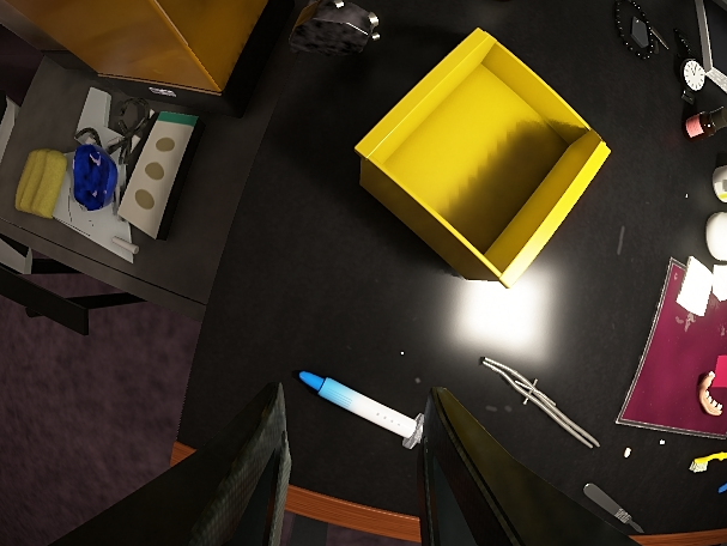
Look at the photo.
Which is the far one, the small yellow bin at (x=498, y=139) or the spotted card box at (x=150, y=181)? spotted card box
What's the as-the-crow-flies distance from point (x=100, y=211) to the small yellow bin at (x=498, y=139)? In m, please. 0.519
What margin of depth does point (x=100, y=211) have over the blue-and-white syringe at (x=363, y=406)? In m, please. 0.197
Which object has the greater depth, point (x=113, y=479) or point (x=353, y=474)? point (x=113, y=479)
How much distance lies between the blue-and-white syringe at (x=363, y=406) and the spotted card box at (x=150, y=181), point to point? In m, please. 0.388
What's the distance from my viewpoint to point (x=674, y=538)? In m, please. 0.292
